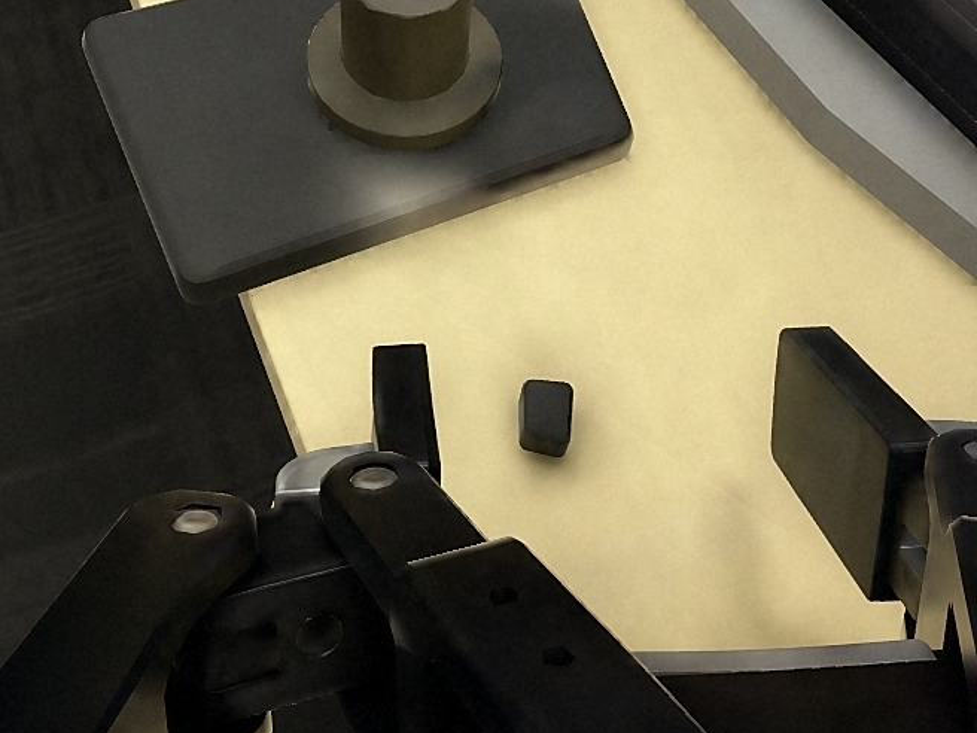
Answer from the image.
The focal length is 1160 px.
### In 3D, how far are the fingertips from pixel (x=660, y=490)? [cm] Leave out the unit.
3.3

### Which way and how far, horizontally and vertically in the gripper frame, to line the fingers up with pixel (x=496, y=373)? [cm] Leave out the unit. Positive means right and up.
(-1.1, -1.1)

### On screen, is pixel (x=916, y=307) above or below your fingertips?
above

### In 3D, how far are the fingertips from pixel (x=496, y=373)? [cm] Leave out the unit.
3.4

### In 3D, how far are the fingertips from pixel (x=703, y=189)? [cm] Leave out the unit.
6.8

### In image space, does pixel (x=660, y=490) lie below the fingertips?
yes

